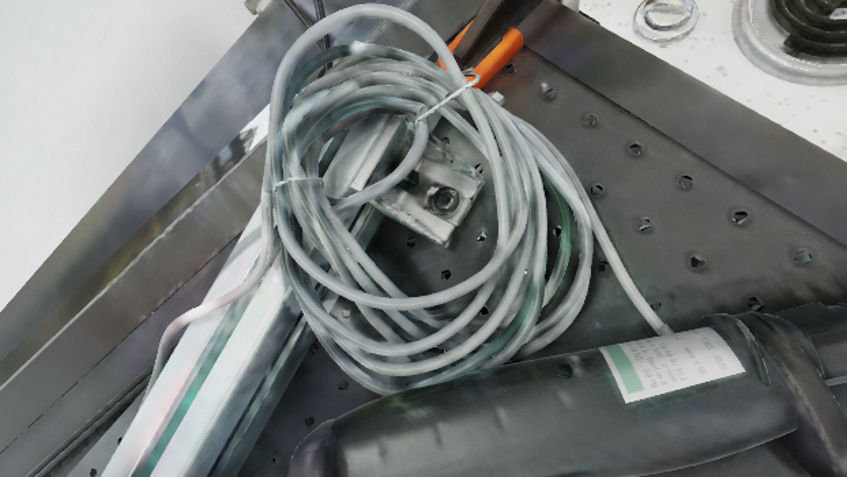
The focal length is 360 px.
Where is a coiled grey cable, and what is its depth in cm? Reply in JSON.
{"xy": [334, 108], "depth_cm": 14.2}
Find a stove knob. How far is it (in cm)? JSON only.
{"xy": [666, 18], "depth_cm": 31.9}
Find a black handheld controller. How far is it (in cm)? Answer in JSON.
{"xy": [631, 393], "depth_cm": 11.5}
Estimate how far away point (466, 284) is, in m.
0.13
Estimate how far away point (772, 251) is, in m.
0.14
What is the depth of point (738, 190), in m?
0.15
